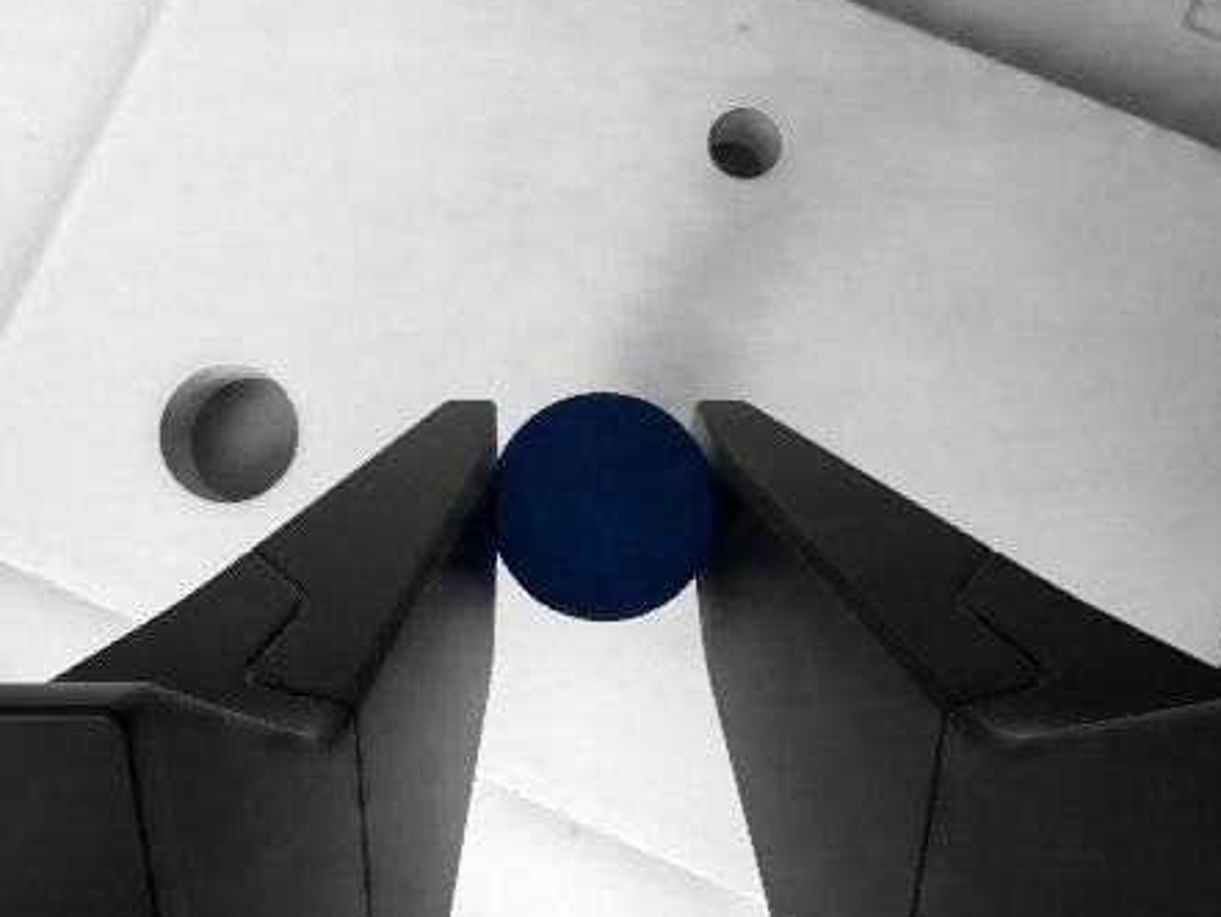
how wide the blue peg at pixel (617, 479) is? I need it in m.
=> 0.016 m
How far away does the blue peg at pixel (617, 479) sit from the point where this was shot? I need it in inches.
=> 3.6 in
